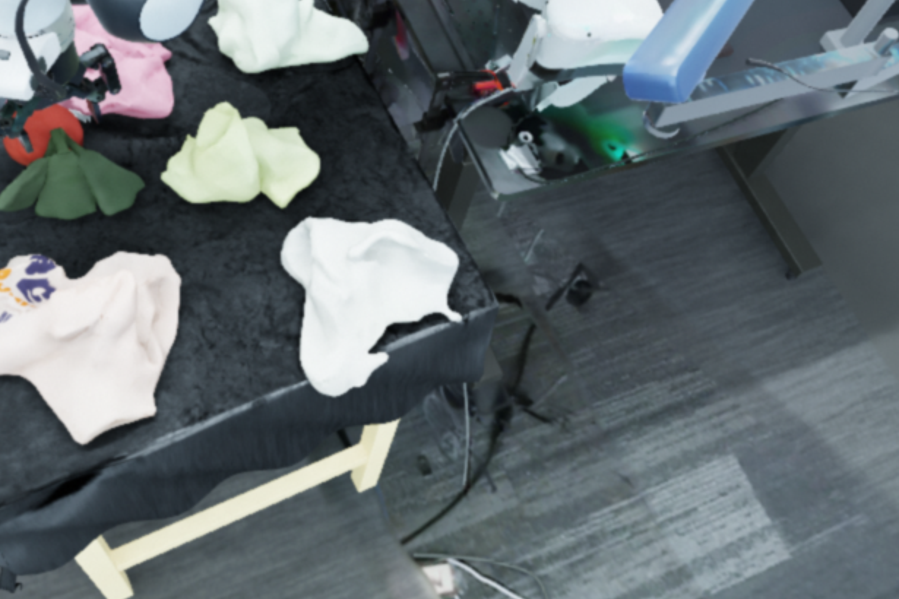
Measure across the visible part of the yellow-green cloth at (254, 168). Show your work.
Physical size ≈ 15.2 cm
Opposite edges: (184, 143), (305, 187)
Size in pixels = √((305 − 184)² + (187 − 143)²) = 129 px
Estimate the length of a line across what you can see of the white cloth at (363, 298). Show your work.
Physical size ≈ 17.6 cm
Opposite edges: (304, 310), (451, 282)
Size in pixels = √((451 − 304)² + (310 − 282)²) = 150 px
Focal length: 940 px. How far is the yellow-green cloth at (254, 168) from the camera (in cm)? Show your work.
Distance = focal length × physical size ÷ size in pixels = 940 × 15.2 ÷ 129 = 110.8 cm
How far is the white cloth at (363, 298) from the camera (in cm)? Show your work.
Distance = focal length × physical size ÷ size in pixels = 940 × 17.6 ÷ 150 = 110.3 cm
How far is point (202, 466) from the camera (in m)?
1.071
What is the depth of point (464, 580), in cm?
186.0
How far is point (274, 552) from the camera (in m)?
1.807
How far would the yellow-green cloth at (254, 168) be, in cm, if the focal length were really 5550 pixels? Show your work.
Distance = focal length × physical size ÷ size in pixels = 5550 × 15.2 ÷ 129 = 654.0 cm
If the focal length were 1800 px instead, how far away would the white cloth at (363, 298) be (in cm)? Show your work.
Distance = focal length × physical size ÷ size in pixels = 1800 × 17.6 ÷ 150 = 211.2 cm
